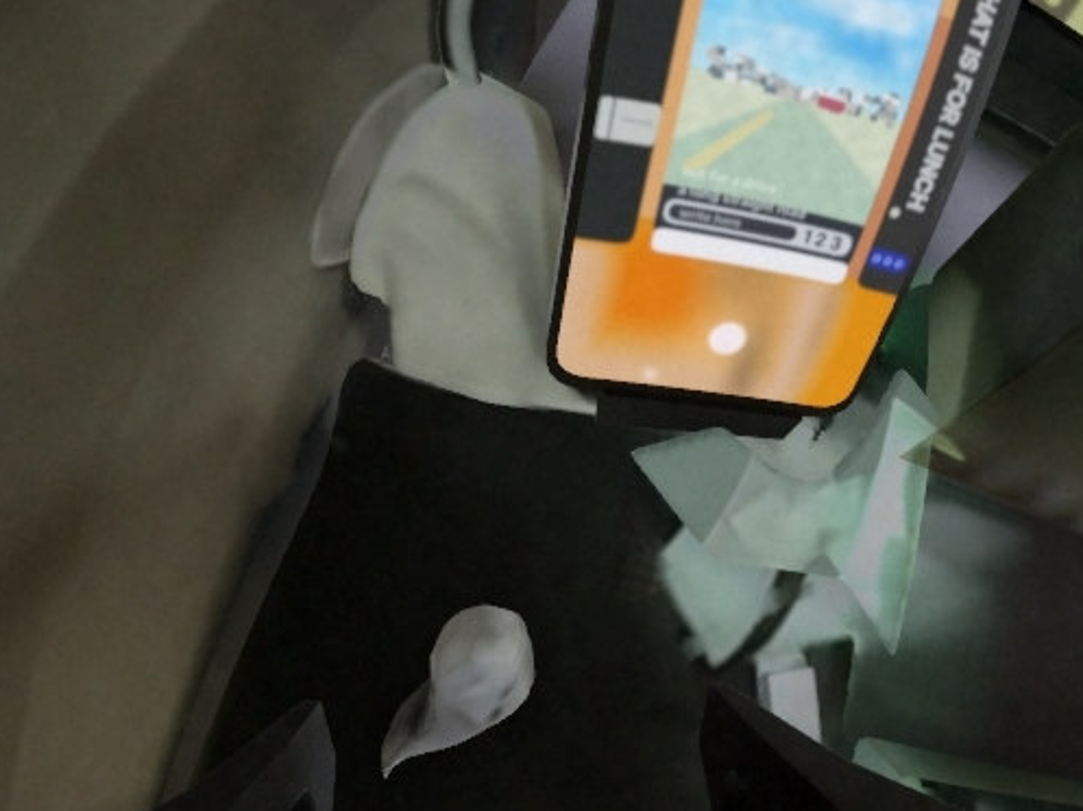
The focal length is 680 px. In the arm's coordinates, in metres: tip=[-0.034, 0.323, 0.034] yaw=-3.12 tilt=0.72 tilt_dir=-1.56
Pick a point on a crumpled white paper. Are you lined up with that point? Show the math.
Crumpled white paper: pixel (489, 681)
Spot straight below the gripper: (514, 718)
Error right in the image ≈ -0.005 m
Error up in the image ≈ 0.008 m
Image right, in the arm's axes = (cos(yaw), sin(yaw)) = (cos(-3.12), sin(-3.12)) = (-1.000, -0.022)
Image up, in the arm's axes = (-sin(yaw), cos(yaw)) = (0.022, -1.000)
Move = error right · image right + error up · image up = -0.005 · (-1.000, -0.022) + 0.008 · (0.022, -1.000) = (0.005, -0.008) m
New position = tip + move = (-0.034, 0.323) + (0.005, -0.008) = (-0.029, 0.315) m
Length of the move = √(0.005² + (-0.008)²) = 0.009 m
Lined up (within 0.02 m)? 0.009 < 0.02, so yes
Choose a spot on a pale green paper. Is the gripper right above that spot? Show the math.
Pale green paper: pixel (779, 511)
Spot straight below the gripper: (514, 718)
Error right in the image ≈ 0.066 m
Error up in the image ≈ 0.044 m
Image right, in the arm's axes = (cos(yaw), sin(yaw)) = (cos(-3.12), sin(-3.12)) = (-1.000, -0.022)
Image up, in the arm's axes = (-sin(yaw), cos(yaw)) = (0.022, -1.000)
Move = error right · image right + error up · image up = 0.066 · (-1.000, -0.022) + 0.044 · (0.022, -1.000) = (-0.065, -0.045) m
New position = tip + move = (-0.034, 0.323) + (-0.065, -0.045) = (-0.099, 0.278) m
Length of the move = √((-0.065)² + (-0.045)²) = 0.079 m
Lined up (within 0.02 m)? 0.079 ≥ 0.02, so no
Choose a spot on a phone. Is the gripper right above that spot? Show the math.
Phone: pixel (800, 105)
Spot straight below the gripper: (514, 718)
Error right in the image ≈ 0.056 m
Error up in the image ≈ 0.102 m
Image right, in the arm's axes = (cos(yaw), sin(yaw)) = (cos(-3.12), sin(-3.12)) = (-1.000, -0.022)
Image up, in the arm's axes = (-sin(yaw), cos(yaw)) = (0.022, -1.000)
Move = error right · image right + error up · image up = 0.056 · (-1.000, -0.022) + 0.102 · (0.022, -1.000) = (-0.054, -0.103) m
New position = tip + move = (-0.034, 0.323) + (-0.054, -0.103) = (-0.088, 0.220) m
Length of the move = √((-0.054)² + (-0.103)²) = 0.116 m
Lined up (within 0.02 m)? 0.116 ≥ 0.02, so no
